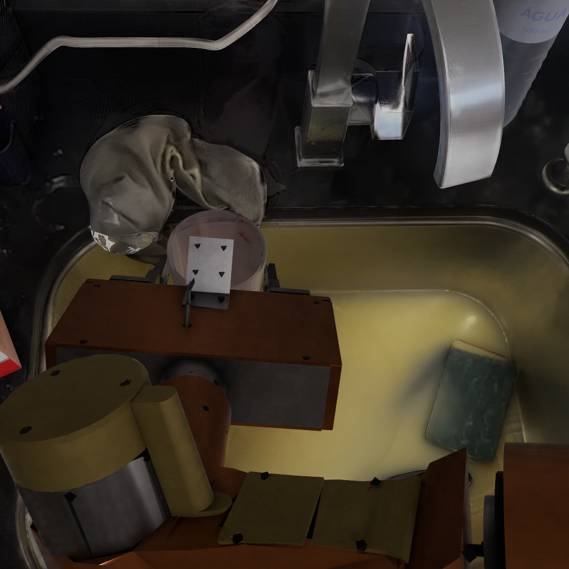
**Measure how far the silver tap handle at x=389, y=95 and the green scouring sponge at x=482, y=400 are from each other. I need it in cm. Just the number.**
33.3

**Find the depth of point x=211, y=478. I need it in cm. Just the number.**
22.3

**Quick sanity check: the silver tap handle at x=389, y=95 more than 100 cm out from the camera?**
No

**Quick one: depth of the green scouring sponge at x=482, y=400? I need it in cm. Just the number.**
68.7

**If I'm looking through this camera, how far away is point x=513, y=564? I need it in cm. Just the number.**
15.8

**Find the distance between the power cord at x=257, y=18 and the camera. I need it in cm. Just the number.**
44.6

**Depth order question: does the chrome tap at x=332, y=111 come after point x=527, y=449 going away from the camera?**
Yes

